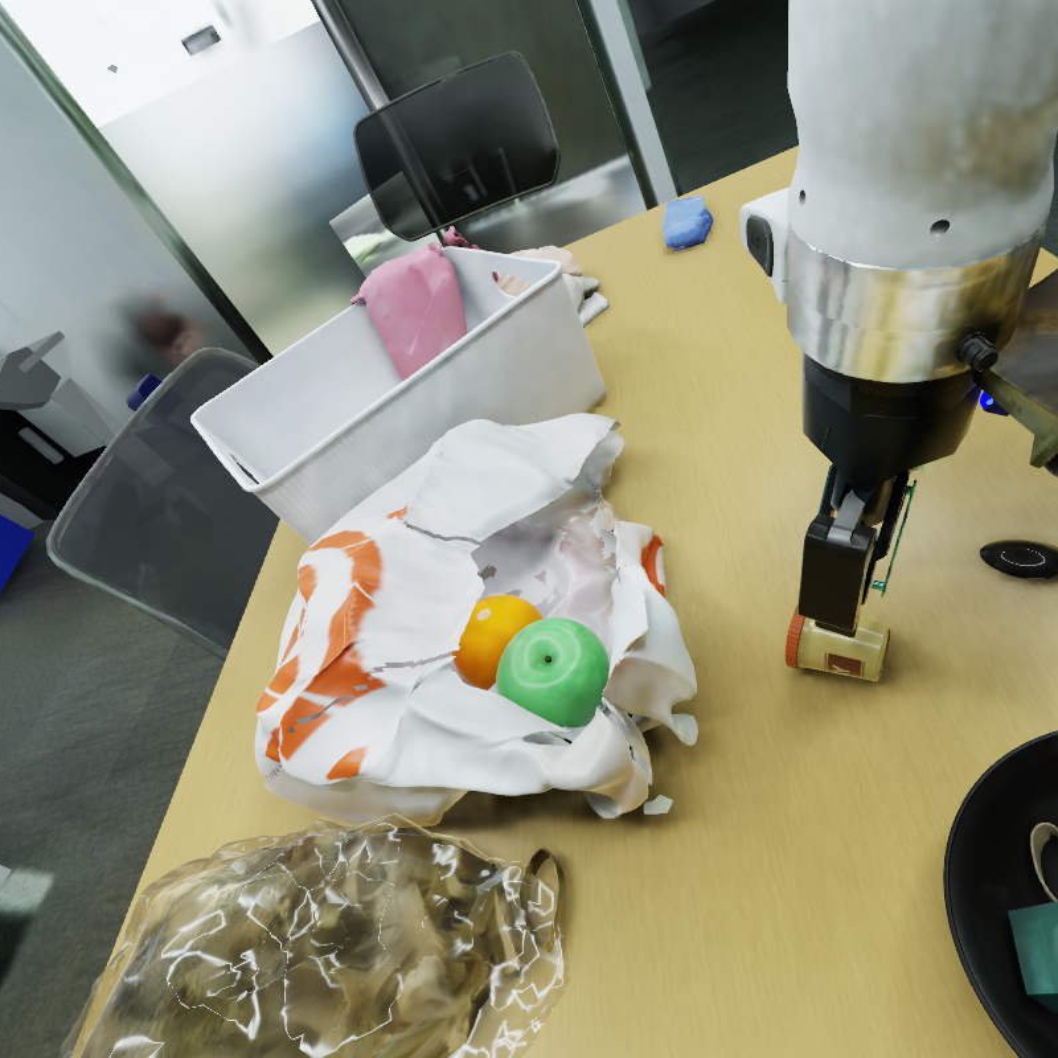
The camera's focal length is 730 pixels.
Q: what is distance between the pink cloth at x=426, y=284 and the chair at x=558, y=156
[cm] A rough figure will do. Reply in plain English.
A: It's about 139 cm.
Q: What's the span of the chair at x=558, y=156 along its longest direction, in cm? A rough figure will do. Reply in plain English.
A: It measures roughly 59 cm.
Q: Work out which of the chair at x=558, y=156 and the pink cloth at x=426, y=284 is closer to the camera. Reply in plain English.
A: It's the pink cloth.
